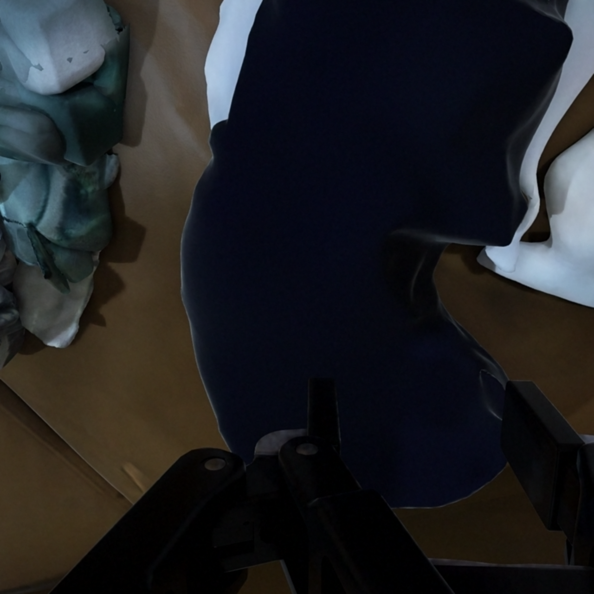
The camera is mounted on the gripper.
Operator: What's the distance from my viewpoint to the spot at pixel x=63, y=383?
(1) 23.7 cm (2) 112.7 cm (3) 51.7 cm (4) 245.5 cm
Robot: (3)
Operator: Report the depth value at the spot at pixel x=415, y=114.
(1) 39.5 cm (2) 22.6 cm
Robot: (2)
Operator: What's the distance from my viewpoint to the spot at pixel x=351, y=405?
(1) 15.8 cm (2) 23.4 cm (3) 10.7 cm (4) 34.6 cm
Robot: (4)
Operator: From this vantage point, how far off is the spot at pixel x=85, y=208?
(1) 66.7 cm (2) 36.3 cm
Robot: (2)
